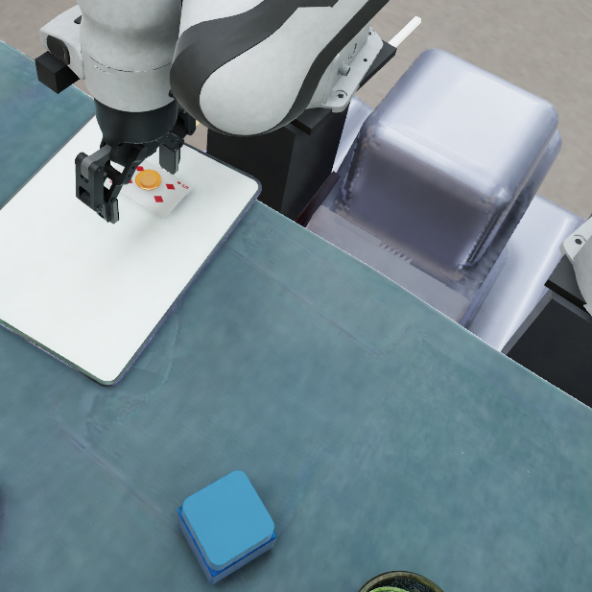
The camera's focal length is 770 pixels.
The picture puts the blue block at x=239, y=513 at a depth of 0.655 metres.
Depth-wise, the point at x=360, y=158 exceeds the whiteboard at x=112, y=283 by 0.178 metres.
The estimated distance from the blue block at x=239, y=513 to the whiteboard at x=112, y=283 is 0.286 metres.
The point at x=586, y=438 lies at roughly 0.799 metres from the camera.
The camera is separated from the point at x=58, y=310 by 0.783 metres.
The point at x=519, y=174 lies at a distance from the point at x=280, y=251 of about 0.312 metres.
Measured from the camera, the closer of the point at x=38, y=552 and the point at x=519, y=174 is the point at x=38, y=552.
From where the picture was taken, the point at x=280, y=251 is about 0.862 metres away.
